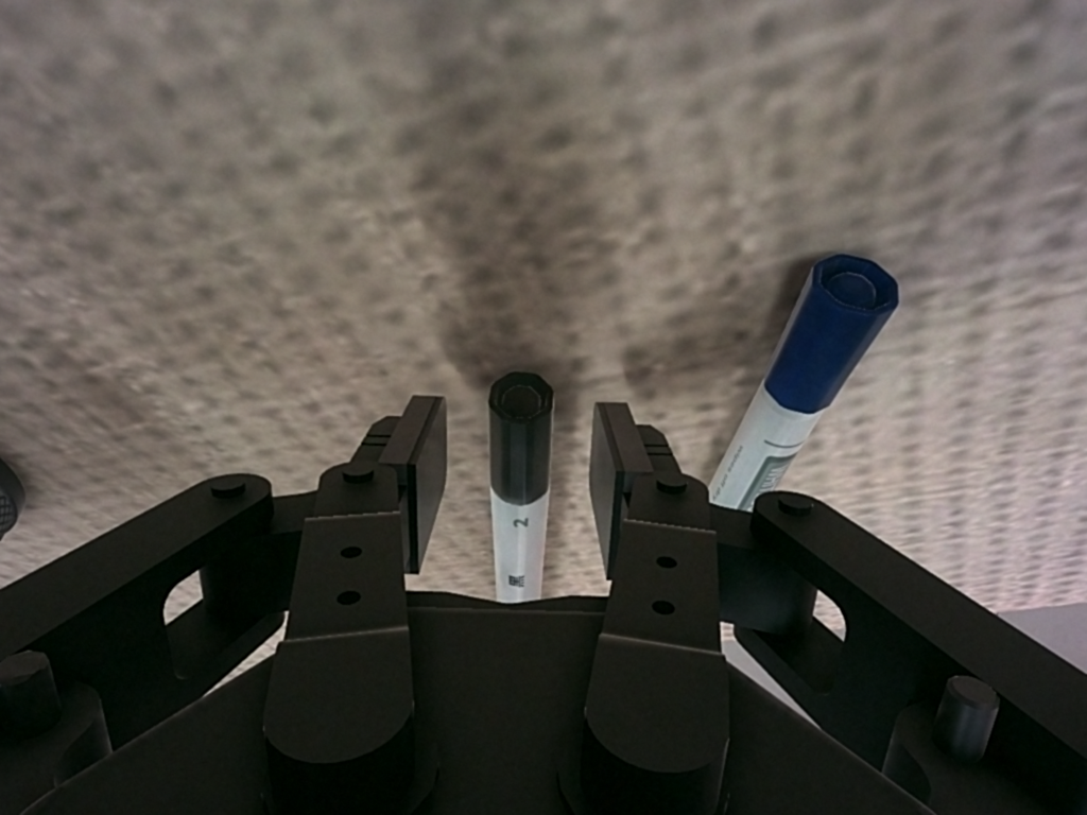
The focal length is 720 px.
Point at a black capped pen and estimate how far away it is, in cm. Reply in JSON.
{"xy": [511, 556], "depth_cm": 20.7}
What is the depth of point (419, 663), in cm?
7.7
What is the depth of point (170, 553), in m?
0.092
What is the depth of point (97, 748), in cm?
7.7
